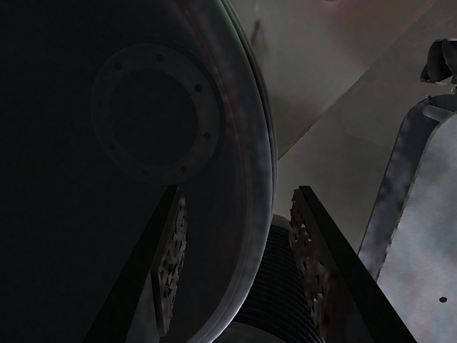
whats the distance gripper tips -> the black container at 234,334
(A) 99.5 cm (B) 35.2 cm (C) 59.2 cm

B

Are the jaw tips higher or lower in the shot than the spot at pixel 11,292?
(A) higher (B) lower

A

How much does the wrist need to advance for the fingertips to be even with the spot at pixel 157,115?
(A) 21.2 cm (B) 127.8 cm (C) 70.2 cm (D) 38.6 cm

A

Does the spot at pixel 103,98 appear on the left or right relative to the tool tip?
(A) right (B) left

B

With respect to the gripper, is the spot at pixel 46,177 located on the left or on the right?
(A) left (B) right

A

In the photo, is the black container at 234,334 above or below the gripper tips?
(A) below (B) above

A

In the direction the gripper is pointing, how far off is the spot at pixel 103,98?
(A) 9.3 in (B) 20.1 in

A

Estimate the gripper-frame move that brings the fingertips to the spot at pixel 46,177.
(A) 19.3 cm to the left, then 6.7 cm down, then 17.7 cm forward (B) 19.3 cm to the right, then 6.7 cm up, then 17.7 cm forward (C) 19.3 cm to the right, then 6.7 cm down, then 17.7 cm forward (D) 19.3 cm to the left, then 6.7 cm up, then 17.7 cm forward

A

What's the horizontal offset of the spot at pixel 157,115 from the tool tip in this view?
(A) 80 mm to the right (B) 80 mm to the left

B

